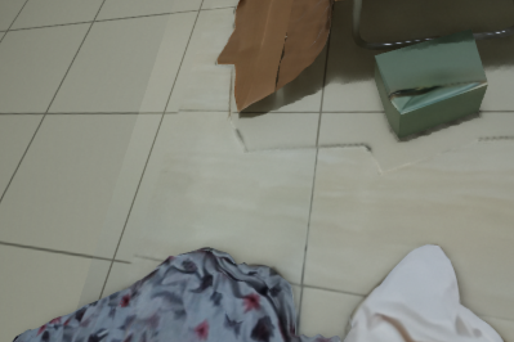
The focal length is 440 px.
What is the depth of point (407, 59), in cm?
89.3
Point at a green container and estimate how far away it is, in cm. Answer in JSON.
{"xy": [450, 66], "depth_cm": 84.8}
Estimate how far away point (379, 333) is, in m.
0.695
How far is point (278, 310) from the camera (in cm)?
75.4
